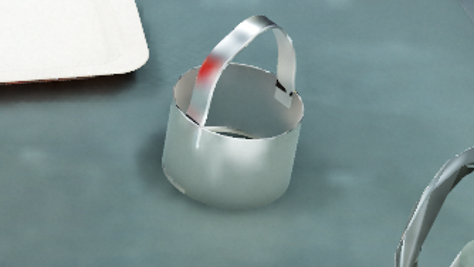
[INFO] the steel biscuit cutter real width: 2.2 inches.
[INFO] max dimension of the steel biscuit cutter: 3.2 inches.
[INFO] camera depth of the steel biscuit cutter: 29.8 inches.
